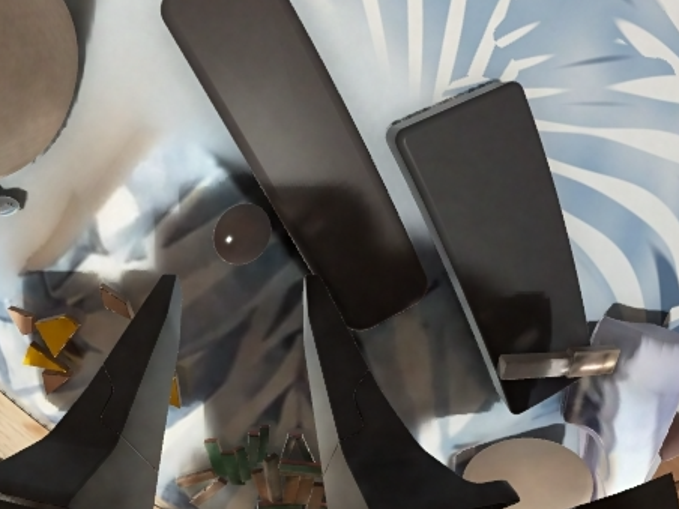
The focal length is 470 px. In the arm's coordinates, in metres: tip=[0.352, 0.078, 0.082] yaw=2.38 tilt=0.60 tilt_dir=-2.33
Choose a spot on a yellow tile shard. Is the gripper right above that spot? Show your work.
Yellow tile shard: pixel (66, 325)
Going straight down, the gripper lands at: (246, 256)
Error right in the image ≈ -0.073 m
Error up in the image ≈ -0.031 m
Image right, in the arm's axes = (cos(yaw), sin(yaw)) = (cos(2.38), sin(2.38)) = (-0.724, 0.690)
Image up, in the arm's axes = (-sin(yaw), cos(yaw)) = (-0.690, -0.724)
Move = error right * image right + error up * image up = -0.073 * (-0.724, 0.690) + (-0.031) * (-0.690, -0.724) = (0.074, -0.028) m
New position = tip + move = (0.352, 0.078) + (0.074, -0.028) = (0.426, 0.050) m
Distance to move = sqrt(0.074^2 + (-0.028)^2) = 0.079 m
Lined up (within 0.02 m)? 0.079 >= 0.02, so no
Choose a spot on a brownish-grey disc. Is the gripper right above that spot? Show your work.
Brownish-grey disc: pixel (235, 236)
Going straight down, the gripper lands at: (246, 256)
Error right in the image ≈ -0.004 m
Error up in the image ≈ 0.007 m
Image right, in the arm's axes = (cos(yaw), sin(yaw)) = (cos(2.38), sin(2.38)) = (-0.724, 0.690)
Image up, in the arm's axes = (-sin(yaw), cos(yaw)) = (-0.690, -0.724)
Move = error right * image right + error up * image up = -0.004 * (-0.724, 0.690) + 0.007 * (-0.690, -0.724) = (-0.002, -0.008) m
New position = tip + move = (0.352, 0.078) + (-0.002, -0.008) = (0.350, 0.070) m
Distance to move = sqrt((-0.002)^2 + (-0.008)^2) = 0.008 m
Lined up (within 0.02 m)? 0.008 < 0.02, so yes
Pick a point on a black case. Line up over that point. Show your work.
Black case: pixel (340, 192)
Going straight down, the gripper lands at: (246, 256)
Error right in the image ≈ 0.030 m
Error up in the image ≈ 0.023 m
Image right, in the arm's axes = (cos(yaw), sin(yaw)) = (cos(2.38), sin(2.38)) = (-0.724, 0.690)
Image up, in the arm's axes = (-sin(yaw), cos(yaw)) = (-0.690, -0.724)
Move = error right * image right + error up * image up = 0.030 * (-0.724, 0.690) + 0.023 * (-0.690, -0.724) = (-0.038, 0.004) m
New position = tip + move = (0.352, 0.078) + (-0.038, 0.004) = (0.314, 0.082) m
Distance to move = sqrt((-0.038)^2 + 0.004^2) = 0.038 m
Already lined up (within 0.02 m)? 0.038 >= 0.02, so no
